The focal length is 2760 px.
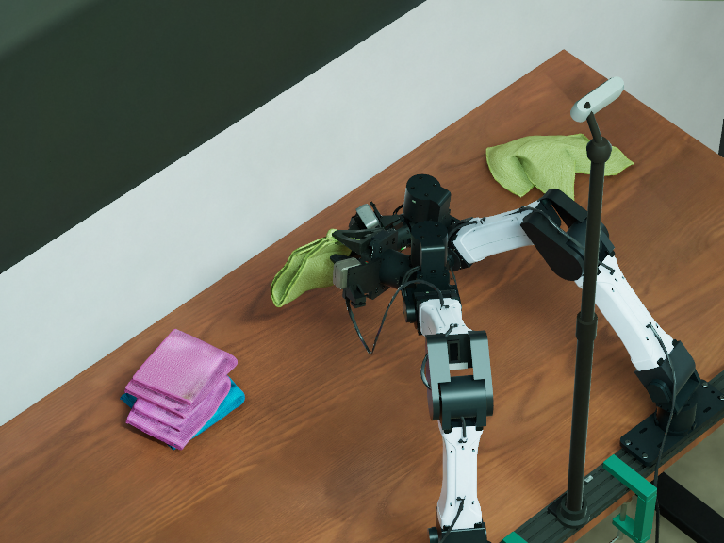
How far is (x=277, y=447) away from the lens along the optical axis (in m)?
4.53

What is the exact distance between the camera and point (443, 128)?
5.04m

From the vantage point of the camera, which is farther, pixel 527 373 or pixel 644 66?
pixel 644 66

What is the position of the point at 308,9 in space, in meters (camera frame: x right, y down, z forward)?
(-0.088, -0.430, 4.534)

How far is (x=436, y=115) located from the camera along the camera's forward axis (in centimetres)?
499.9

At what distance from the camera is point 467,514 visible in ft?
13.68

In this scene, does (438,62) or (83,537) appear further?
(438,62)

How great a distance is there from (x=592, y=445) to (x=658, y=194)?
60.0 cm

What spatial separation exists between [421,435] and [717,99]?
1.53 m

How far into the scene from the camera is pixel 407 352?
4.67 m

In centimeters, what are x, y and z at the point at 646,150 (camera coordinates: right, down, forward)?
(51.6, -22.0, 501.0)

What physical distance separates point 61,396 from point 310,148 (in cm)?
61.1

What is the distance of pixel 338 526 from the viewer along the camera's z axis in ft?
14.49

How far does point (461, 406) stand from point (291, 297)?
0.53 metres

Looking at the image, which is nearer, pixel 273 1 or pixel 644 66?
pixel 273 1

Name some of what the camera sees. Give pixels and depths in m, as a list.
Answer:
- blue folded cloth [237,397]: 4.570 m
- purple folded cloth [174,367]: 4.539 m

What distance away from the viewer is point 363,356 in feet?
15.30

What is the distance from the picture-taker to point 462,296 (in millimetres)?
4760
